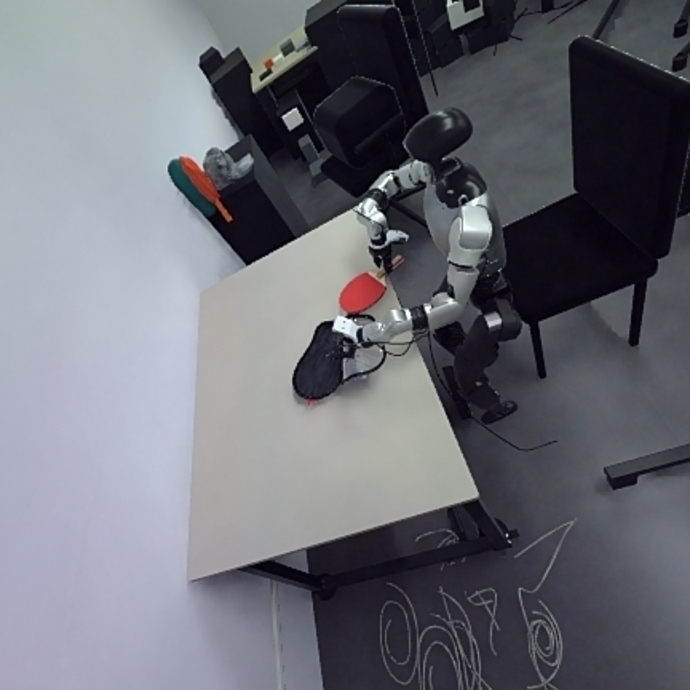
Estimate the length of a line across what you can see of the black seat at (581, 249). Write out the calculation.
Real size ≈ 103.4 cm
Edge pixels: (538, 376), (647, 62)
Apparent size = √((647 − 538)² + (376 − 62)²) = 332 px
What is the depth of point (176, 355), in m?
1.560
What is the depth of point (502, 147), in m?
2.545
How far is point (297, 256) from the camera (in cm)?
169.3
